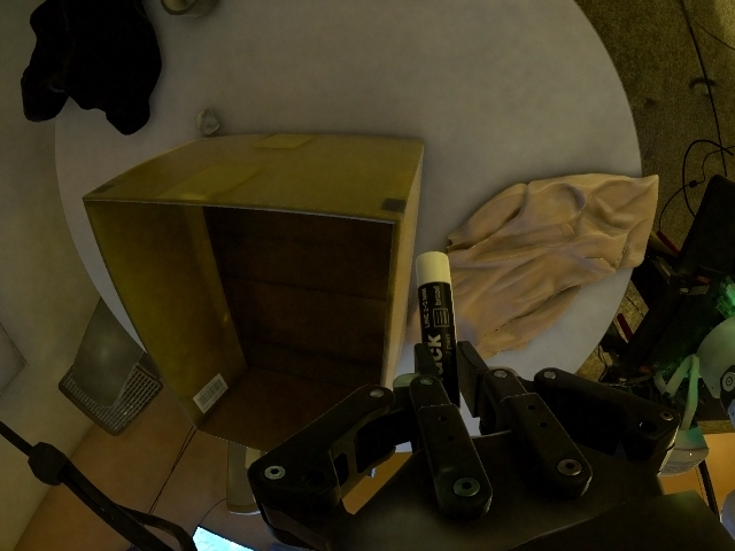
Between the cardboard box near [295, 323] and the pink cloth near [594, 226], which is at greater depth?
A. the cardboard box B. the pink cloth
A.
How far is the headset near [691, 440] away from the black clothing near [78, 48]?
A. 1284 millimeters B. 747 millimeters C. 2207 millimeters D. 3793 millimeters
A.
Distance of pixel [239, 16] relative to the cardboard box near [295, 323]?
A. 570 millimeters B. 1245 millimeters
A.
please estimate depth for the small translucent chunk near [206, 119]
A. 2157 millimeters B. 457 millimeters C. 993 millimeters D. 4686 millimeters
B.
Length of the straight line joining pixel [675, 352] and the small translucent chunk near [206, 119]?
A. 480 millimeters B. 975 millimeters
B.
